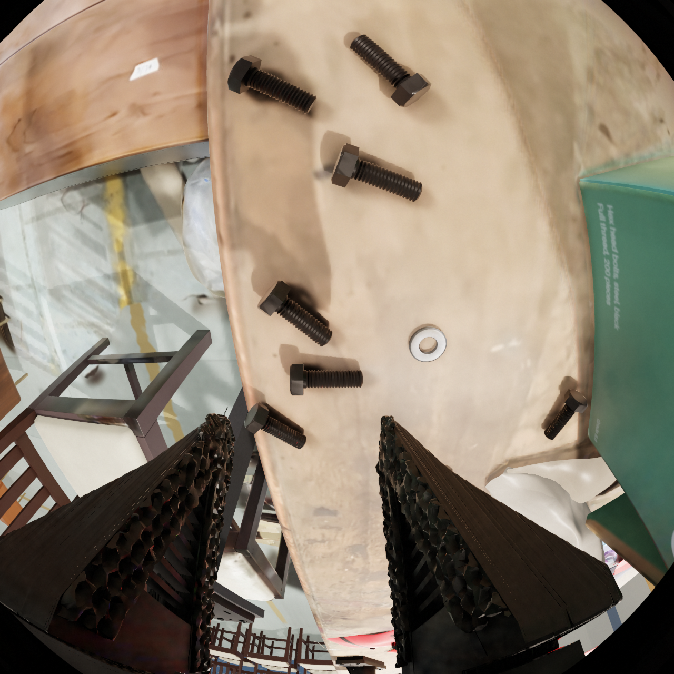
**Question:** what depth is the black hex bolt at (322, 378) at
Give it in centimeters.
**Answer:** 13.4 cm

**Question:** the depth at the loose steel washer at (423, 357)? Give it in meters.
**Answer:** 0.136 m

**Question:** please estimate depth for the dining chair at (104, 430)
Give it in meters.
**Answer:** 0.575 m

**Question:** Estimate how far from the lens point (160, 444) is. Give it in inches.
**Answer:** 26.1 in

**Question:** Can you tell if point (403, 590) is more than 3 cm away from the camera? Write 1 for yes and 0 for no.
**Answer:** 1

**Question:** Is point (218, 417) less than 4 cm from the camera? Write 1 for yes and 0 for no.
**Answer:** 0

